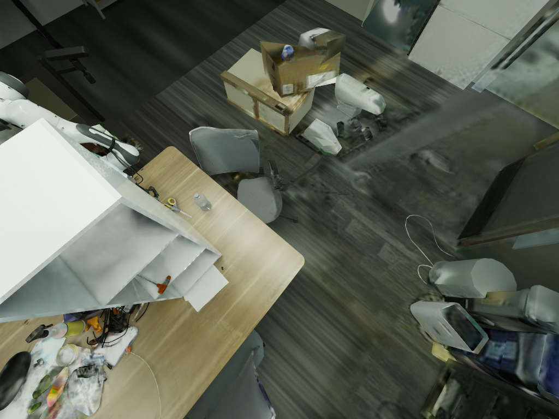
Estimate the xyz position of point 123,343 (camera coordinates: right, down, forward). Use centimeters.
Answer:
(-80.9, 69.6, 115.1)

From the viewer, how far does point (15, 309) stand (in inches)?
17.52

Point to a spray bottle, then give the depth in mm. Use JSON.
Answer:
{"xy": [66, 327], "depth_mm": 1068}

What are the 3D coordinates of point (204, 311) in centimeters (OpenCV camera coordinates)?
(-40.8, 55.4, 121.0)

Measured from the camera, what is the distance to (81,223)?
42.8 centimetres

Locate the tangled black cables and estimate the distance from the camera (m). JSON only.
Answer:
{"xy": [122, 323], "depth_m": 1.161}

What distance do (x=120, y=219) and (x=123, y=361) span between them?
878 millimetres

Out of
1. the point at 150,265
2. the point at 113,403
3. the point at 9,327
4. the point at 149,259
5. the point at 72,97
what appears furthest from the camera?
the point at 72,97

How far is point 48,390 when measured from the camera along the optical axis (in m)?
1.08

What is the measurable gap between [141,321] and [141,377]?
0.26 m

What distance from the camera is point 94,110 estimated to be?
142.2cm

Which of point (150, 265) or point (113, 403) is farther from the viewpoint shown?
point (113, 403)

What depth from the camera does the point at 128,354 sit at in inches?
44.85

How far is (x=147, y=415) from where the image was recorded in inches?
41.73

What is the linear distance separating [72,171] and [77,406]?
1291 millimetres

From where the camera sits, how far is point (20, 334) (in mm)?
1158

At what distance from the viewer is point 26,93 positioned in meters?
0.83

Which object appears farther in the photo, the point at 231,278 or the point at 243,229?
the point at 243,229

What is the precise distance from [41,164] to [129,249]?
0.33 meters
